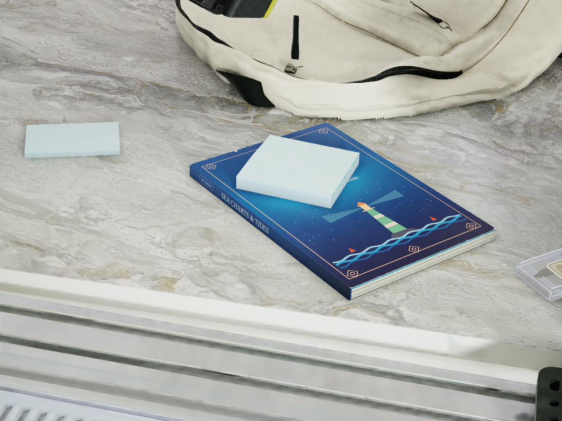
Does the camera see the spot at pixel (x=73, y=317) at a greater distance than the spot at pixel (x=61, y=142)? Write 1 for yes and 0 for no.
0
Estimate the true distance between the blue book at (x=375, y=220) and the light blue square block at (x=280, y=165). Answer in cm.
roughly 9.2 cm
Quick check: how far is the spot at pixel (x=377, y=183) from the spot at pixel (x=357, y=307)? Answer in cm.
roughly 15.2 cm
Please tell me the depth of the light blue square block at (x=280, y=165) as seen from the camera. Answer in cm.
roughly 91.1 cm
